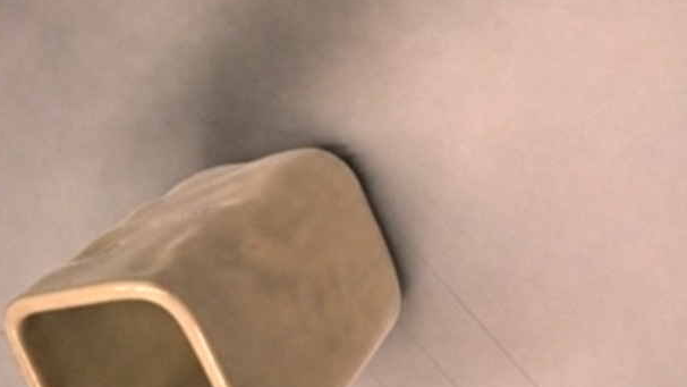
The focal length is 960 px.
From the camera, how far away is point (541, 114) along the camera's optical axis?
0.319 m

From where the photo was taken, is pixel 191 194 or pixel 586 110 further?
pixel 191 194

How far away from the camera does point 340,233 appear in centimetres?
34.1

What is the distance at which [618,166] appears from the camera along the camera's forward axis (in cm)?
31.3

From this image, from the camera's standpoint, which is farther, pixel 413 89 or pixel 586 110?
pixel 413 89

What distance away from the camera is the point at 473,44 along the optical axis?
32.0 centimetres

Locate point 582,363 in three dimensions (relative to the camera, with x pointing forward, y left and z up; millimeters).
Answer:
(355, -89, -63)

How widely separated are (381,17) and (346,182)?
0.061 m

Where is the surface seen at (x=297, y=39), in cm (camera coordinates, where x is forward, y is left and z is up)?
(35.2, 1.7, 5.6)

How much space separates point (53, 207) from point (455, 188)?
201mm

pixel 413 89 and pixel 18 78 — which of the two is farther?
pixel 18 78

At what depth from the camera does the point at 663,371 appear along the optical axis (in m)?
0.339

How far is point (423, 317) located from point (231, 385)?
0.115 meters

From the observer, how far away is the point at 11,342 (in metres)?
0.322

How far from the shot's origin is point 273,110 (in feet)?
1.220

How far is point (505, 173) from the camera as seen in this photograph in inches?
13.20

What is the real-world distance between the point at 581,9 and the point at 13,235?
302 mm
